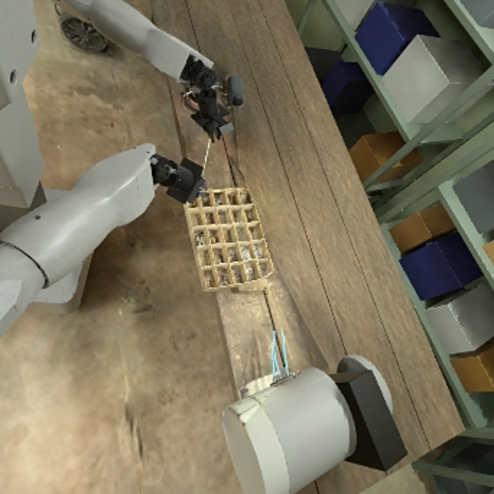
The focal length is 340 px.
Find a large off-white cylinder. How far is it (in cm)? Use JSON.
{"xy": [282, 442], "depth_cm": 67.2}
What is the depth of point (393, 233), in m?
1.741
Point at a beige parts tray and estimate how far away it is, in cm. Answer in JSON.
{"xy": [250, 231], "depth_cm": 110.5}
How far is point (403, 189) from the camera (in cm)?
204.5
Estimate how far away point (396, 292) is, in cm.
123.7
